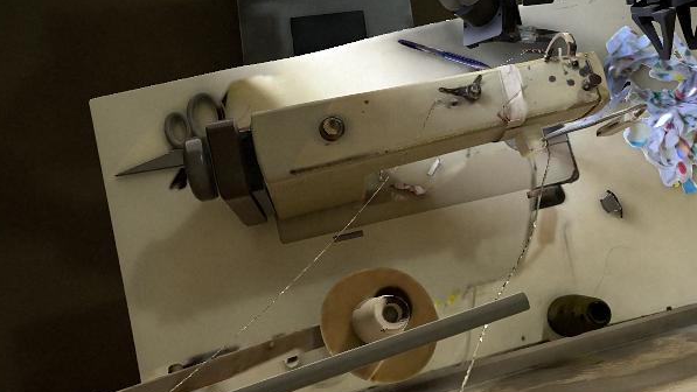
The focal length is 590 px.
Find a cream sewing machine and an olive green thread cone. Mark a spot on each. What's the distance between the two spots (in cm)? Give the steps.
Cream sewing machine: at (294, 146), depth ≈ 68.4 cm
Olive green thread cone: at (570, 319), depth ≈ 80.7 cm
Offset across the image ≈ 43.1 cm
Depth offset = 80.7 - 68.4 = 12.3 cm
Distance = √(offset across the image² + depth offset²) = √(43.1² + 12.3²) = 44.8 cm
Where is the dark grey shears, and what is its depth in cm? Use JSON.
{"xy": [174, 159], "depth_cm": 89.6}
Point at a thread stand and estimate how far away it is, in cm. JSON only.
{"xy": [403, 350], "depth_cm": 23.5}
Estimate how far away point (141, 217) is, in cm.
88.8
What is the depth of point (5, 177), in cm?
168.6
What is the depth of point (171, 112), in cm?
90.4
